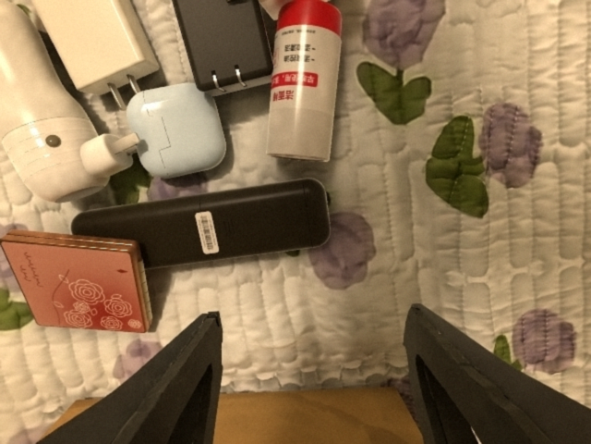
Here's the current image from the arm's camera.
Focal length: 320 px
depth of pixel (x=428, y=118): 7 in.
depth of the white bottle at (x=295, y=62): 6 in.
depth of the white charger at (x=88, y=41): 7 in.
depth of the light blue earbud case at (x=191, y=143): 7 in.
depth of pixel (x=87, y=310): 8 in.
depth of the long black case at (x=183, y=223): 7 in.
